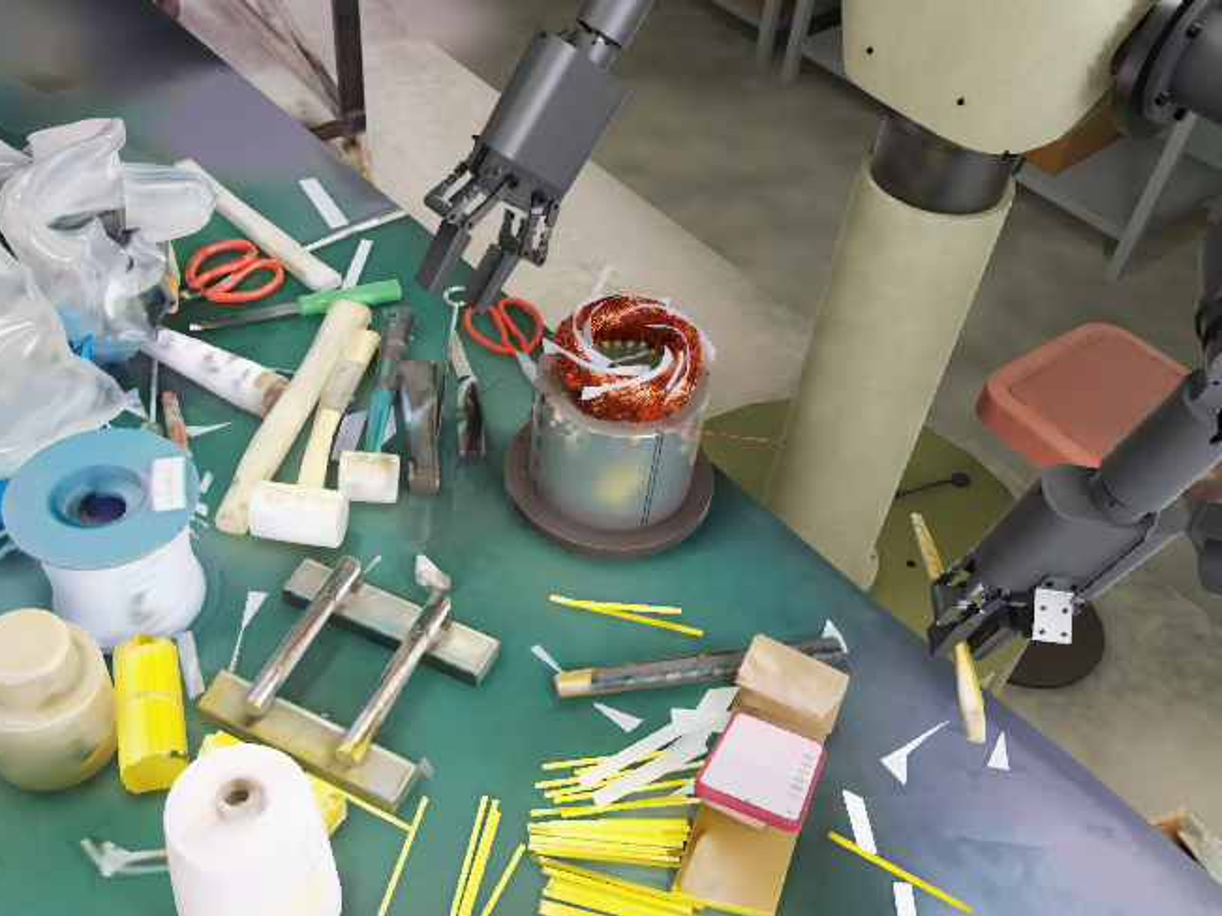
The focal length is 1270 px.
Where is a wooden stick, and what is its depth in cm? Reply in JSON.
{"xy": [971, 706], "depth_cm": 93.7}
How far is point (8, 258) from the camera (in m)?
1.154
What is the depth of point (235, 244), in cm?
149.9
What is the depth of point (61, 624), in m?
0.977
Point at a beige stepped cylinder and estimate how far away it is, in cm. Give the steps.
Location: (51, 693)
Edges: (1, 615), (83, 780)
Span in pixels = sqrt((83 - 1)^2 + (780 - 615)^2) = 184 px
Physical span ≈ 15.2 cm
Distance = focal length * physical span / span in pixels = 1270 * 15.2 / 184 = 104.9 cm
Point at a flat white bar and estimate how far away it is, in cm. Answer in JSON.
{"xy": [259, 229], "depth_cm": 149.7}
